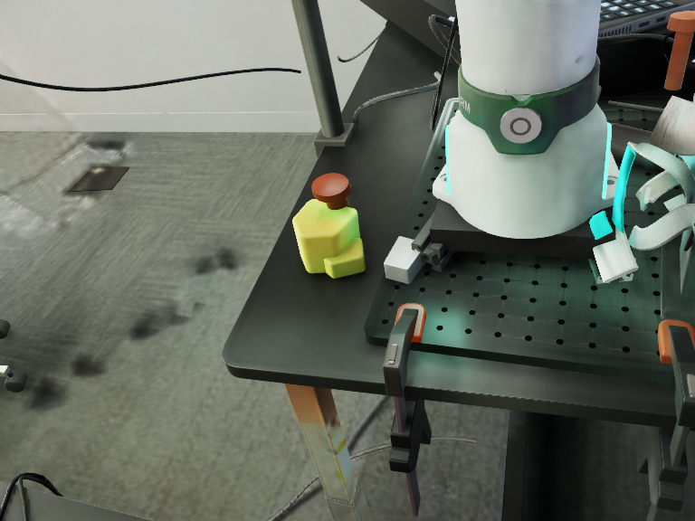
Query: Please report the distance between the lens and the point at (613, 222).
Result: 55.5 centimeters
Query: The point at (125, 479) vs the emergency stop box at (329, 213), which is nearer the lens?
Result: the emergency stop box at (329, 213)
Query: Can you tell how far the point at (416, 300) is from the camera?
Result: 59.3 centimeters
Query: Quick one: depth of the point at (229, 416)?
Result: 160.0 centimeters
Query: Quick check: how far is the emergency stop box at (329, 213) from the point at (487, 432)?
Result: 97.5 centimeters
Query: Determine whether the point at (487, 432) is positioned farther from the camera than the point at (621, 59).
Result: yep
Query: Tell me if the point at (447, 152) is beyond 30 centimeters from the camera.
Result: yep
